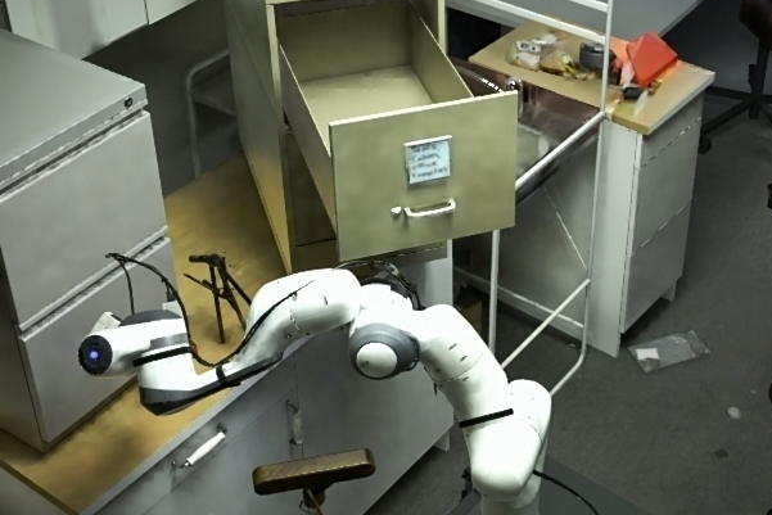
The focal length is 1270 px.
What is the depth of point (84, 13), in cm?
292.3
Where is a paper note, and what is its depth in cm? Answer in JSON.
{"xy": [425, 158], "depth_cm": 229.9}
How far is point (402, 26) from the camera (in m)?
2.907
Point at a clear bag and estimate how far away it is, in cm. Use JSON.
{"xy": [654, 355], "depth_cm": 412.9}
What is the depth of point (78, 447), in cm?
256.3
